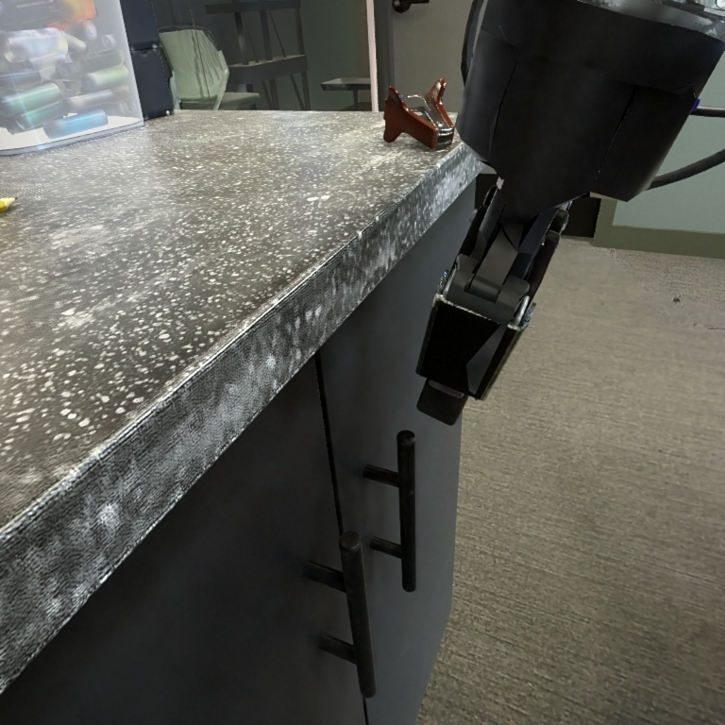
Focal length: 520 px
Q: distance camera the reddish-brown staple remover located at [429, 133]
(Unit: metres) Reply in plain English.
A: Approximately 0.350m.
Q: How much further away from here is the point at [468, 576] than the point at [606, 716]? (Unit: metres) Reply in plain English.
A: Roughly 0.212m.
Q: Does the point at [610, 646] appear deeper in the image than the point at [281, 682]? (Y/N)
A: Y.
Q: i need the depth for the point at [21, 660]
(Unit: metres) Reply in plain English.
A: Maybe 0.117m.
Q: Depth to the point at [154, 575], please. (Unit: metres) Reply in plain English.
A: 0.173m from the camera.
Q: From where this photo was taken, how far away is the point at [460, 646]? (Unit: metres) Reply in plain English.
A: Roughly 0.923m.
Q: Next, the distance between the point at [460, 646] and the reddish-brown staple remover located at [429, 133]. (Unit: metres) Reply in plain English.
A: Straight line: 0.881m.
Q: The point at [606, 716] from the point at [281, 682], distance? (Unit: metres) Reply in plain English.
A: It comes to 0.787m.
